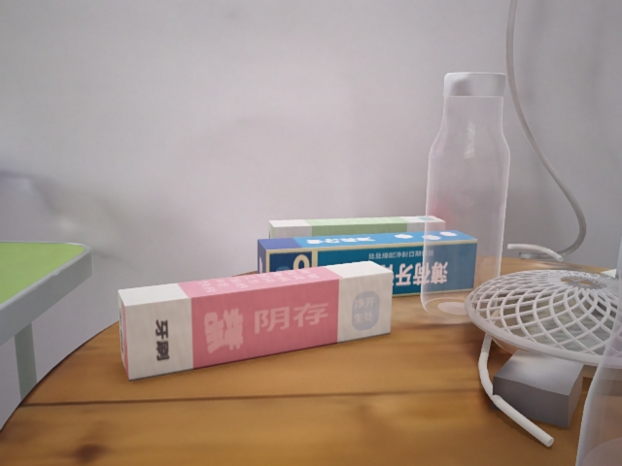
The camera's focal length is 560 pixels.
- 30 mm: is the clear bottle near (x=477, y=102) wider than that?
- Yes.
- Judging by the image, how wide do you think the pink box near (x=327, y=293) is in mm?
- Roughly 61 mm.
- If I'm looking through this camera, how far away is the grey block in mm?
- Roughly 334 mm.
